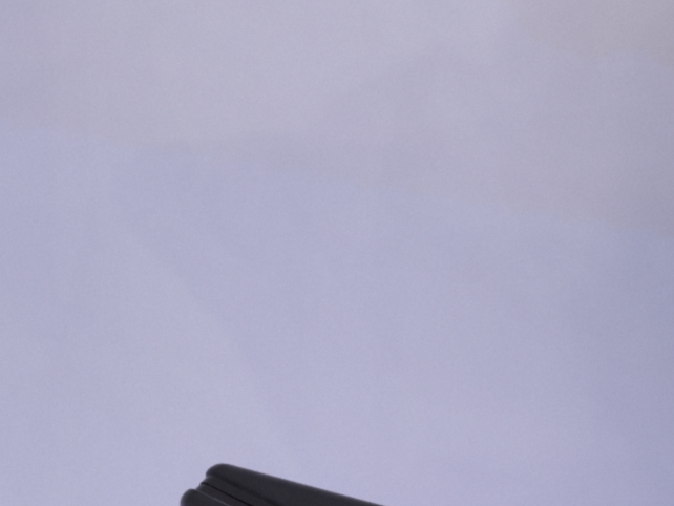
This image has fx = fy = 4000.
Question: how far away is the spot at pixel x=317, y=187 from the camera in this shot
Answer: 515mm from the camera.

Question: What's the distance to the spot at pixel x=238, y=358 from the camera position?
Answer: The depth is 534mm.

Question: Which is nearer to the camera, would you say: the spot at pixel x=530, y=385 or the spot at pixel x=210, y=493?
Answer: Closer: the spot at pixel x=210, y=493

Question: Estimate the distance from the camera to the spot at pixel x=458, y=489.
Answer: Its depth is about 539mm.

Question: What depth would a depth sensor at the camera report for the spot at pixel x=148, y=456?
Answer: 548mm from the camera.

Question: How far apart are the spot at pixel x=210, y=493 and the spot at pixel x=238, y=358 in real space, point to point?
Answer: Estimated: 135mm.

